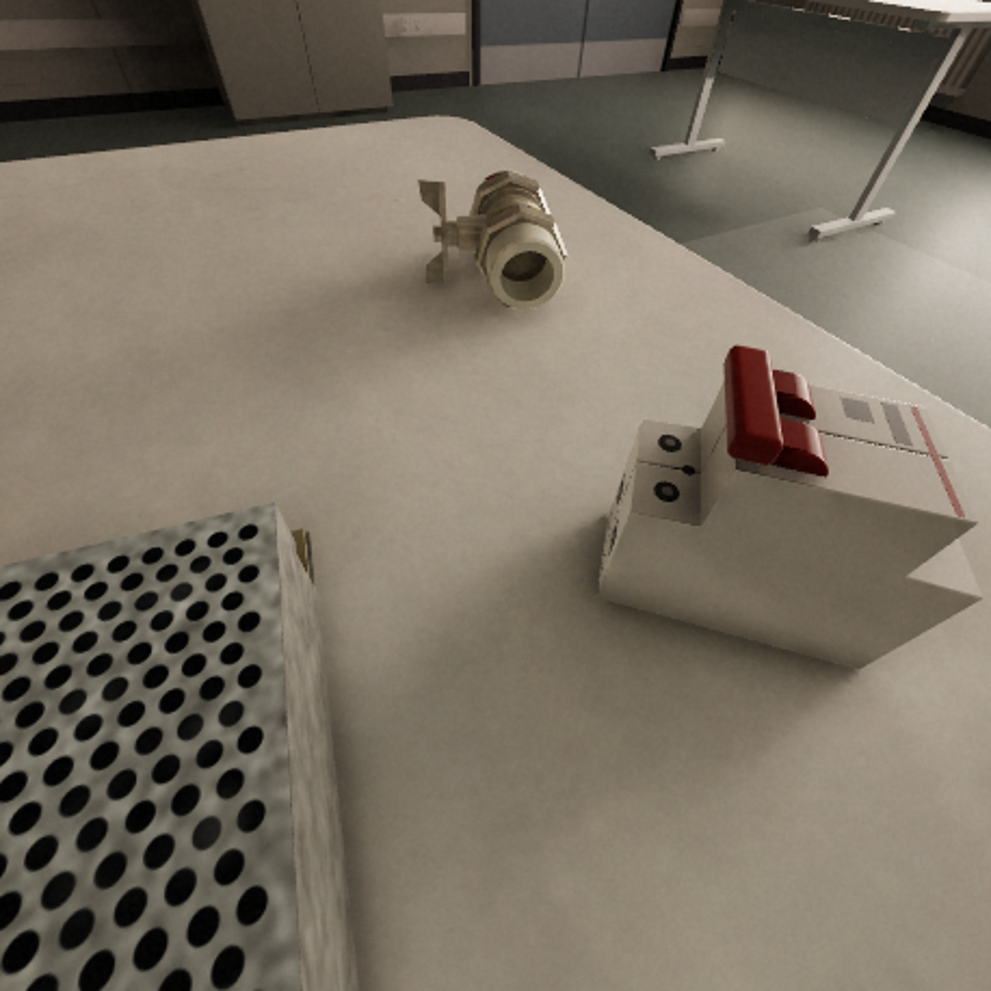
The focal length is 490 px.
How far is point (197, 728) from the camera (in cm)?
8.7
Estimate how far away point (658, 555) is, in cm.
12.5
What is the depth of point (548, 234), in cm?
22.9
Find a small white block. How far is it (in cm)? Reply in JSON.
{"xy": [767, 505], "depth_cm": 10.2}
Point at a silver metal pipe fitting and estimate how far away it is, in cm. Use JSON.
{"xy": [529, 245], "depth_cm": 21.9}
